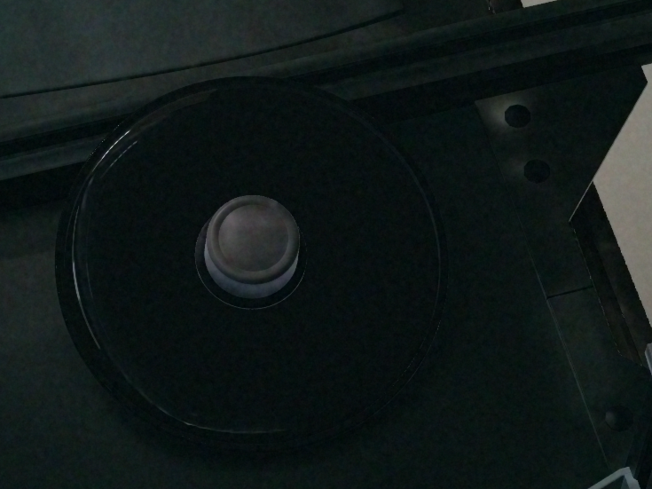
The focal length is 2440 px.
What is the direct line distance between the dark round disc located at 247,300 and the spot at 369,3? about 12.7 centimeters
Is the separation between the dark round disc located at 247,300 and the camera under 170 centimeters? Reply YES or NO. YES
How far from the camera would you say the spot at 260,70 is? about 76.3 centimeters
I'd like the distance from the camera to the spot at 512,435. about 72.5 centimeters
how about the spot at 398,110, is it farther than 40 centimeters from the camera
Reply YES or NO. YES
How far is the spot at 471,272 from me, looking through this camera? about 75.2 centimeters
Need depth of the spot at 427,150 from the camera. about 77.3 centimeters
